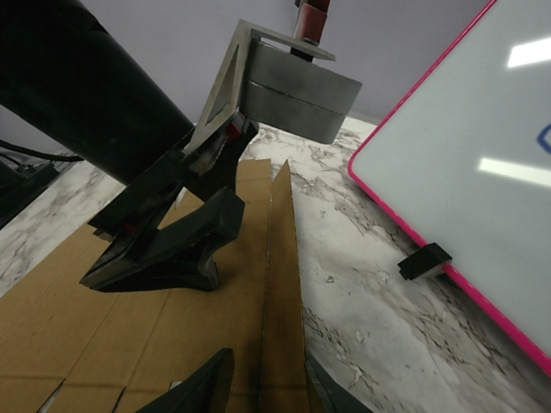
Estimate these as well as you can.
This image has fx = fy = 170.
The lateral and vertical move bringing the gripper in line with the point at <477, 147> is 15.6 cm right and 10.8 cm up.
Relative to my fingers, the point at <11, 308> is on my left.
The point at <477, 147> lies at roughly 12.6 cm from the camera.
The along-axis distance from the fingertips to the point at <11, 308> works out to 6.3 cm.
Measured from the fingertips, the point at <409, 217> is 15.1 cm away.
